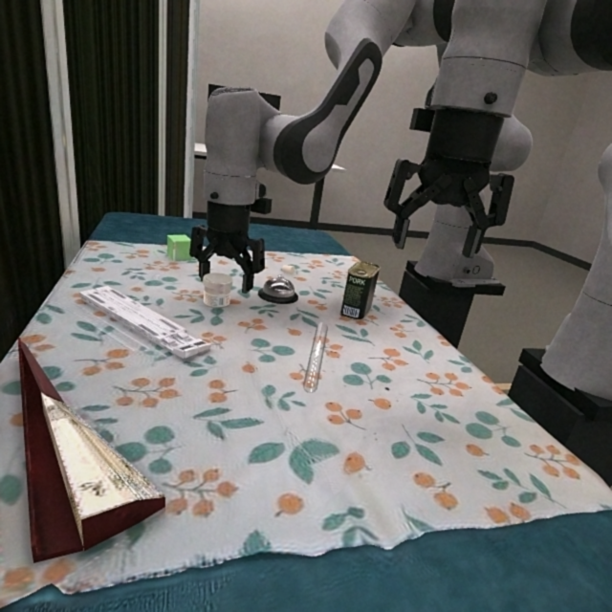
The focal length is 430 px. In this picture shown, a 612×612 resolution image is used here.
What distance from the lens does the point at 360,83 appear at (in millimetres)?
684

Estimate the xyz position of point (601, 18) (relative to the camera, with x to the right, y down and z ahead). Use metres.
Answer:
(0.250, -0.243, 0.362)

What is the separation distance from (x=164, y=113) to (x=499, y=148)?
126.6cm

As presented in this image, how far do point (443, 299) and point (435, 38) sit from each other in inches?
23.05

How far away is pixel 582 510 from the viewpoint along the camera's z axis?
1.517ft

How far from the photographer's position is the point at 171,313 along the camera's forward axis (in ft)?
2.48

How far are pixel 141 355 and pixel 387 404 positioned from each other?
358 millimetres

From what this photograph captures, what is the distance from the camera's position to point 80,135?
1205 millimetres

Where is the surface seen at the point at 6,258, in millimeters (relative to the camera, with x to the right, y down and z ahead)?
(-808, -128, 1155)

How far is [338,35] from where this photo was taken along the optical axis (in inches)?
27.69

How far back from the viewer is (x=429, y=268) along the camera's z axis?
3.623ft

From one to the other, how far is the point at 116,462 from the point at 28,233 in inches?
39.96

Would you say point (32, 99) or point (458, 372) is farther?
point (32, 99)

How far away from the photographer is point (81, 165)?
1.23 m

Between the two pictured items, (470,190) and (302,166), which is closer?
(470,190)

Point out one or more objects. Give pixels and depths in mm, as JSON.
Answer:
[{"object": "green cube", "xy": [177, 244], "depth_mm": 991}, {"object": "meat can", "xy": [359, 286], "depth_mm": 811}, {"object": "white jar", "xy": [224, 295], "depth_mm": 794}, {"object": "long white bar", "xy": [117, 303], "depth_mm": 727}, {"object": "glass tube", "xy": [316, 358], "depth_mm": 642}]

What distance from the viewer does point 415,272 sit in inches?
45.97

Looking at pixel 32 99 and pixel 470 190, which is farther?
pixel 32 99
